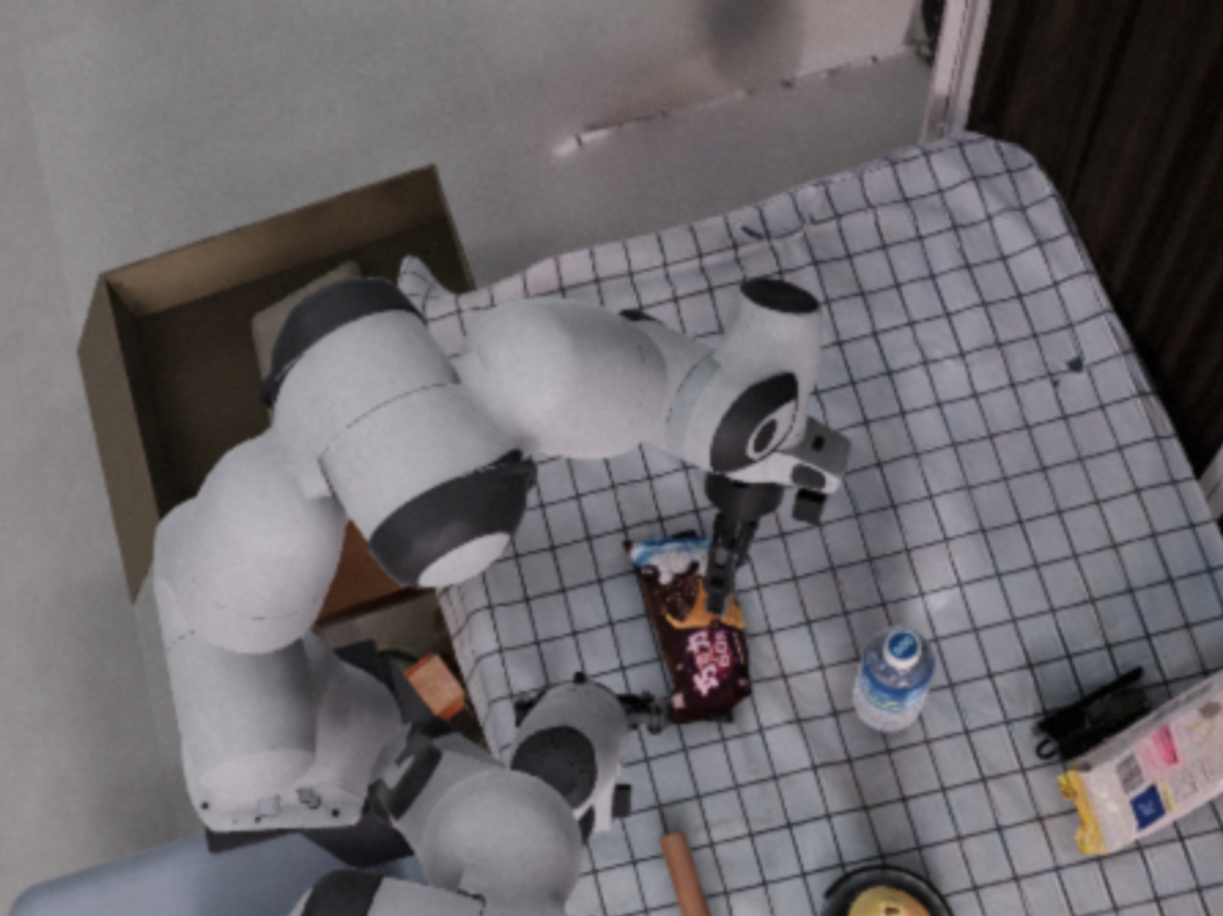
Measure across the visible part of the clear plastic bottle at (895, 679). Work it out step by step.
Real span: about 6.4 cm
Endpoints: (858, 667), (929, 690)
Span in pixels = sqrt((929 - 858)^2 + (690 - 667)^2) = 75 px
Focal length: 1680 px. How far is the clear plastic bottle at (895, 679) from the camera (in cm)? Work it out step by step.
Distance from the camera = focal length * real span / span in pixels = 1680 * 6.4 / 75 = 143.4 cm
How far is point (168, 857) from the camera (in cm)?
202.6
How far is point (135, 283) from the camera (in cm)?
228.1
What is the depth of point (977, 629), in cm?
163.4
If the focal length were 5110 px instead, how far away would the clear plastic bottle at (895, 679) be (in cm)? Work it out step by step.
Distance from the camera = focal length * real span / span in pixels = 5110 * 6.4 / 75 = 436.1 cm
